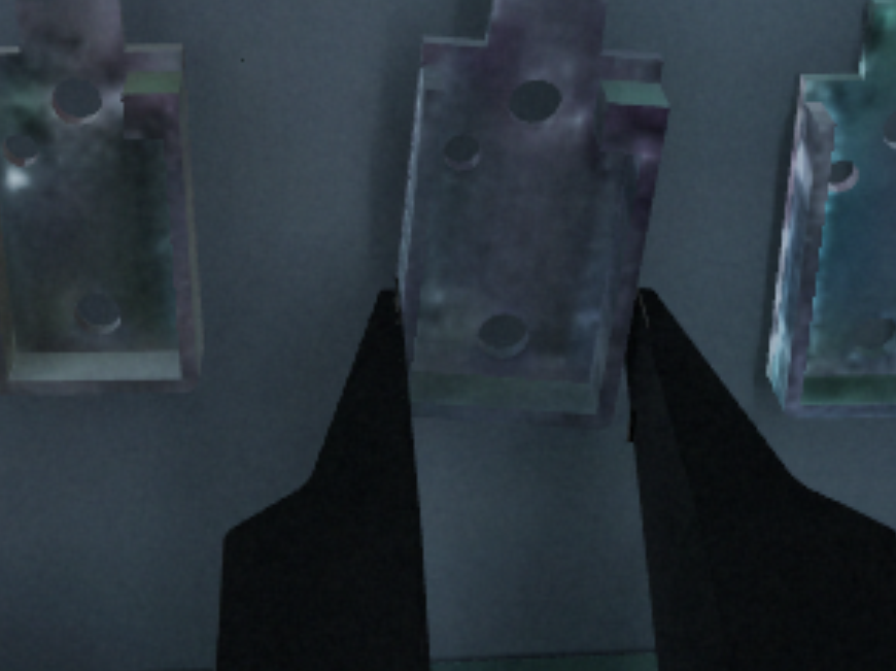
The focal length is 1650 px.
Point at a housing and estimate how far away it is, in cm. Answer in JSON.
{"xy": [545, 217], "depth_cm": 13.3}
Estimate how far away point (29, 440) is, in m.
0.160
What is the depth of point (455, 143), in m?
0.146
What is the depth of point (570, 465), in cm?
16.1
